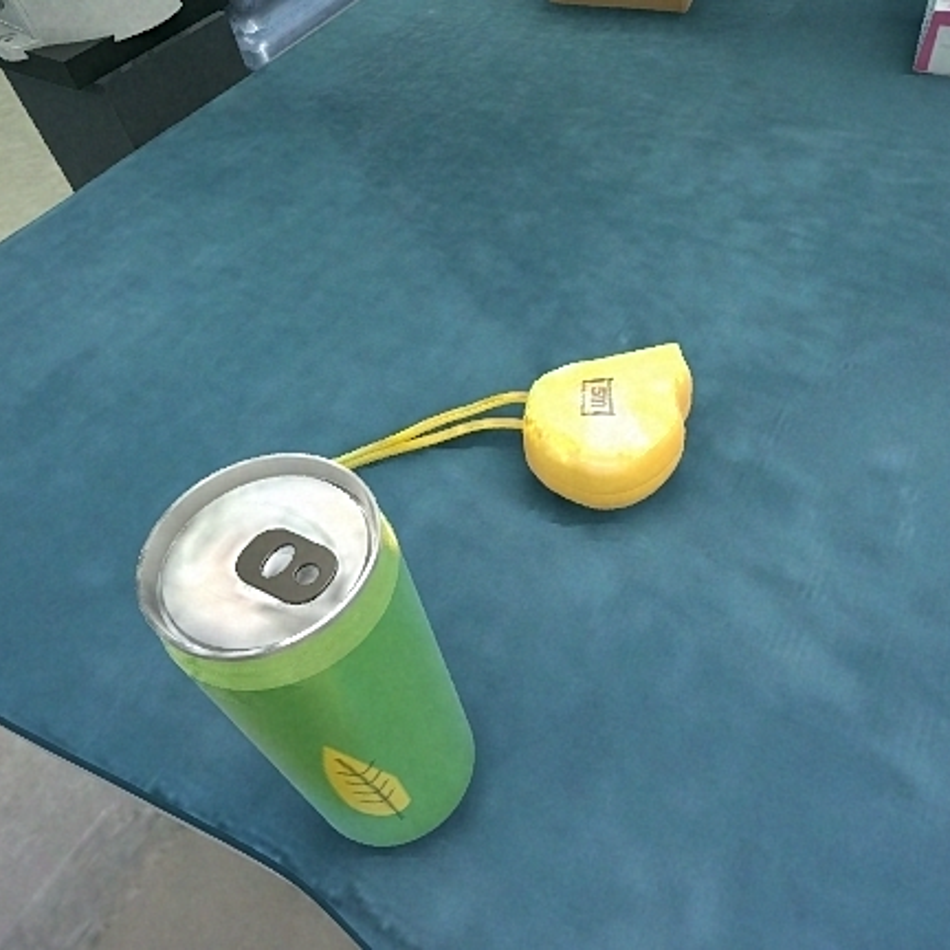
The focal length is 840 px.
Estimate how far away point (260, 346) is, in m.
0.458
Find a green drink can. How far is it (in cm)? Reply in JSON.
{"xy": [262, 610], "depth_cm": 18.7}
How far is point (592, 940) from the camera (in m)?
0.270
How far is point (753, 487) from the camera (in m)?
0.379
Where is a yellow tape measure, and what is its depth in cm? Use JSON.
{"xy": [621, 454], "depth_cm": 34.9}
